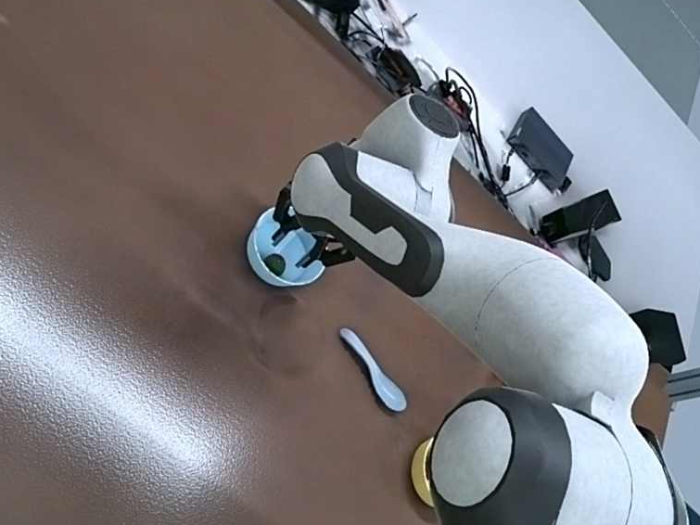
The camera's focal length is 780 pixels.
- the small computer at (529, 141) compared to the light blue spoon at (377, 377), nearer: light blue spoon
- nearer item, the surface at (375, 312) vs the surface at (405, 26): surface at (375, 312)
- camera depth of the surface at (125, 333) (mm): 1000
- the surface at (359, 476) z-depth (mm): 1124
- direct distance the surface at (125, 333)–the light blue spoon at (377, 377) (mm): 379
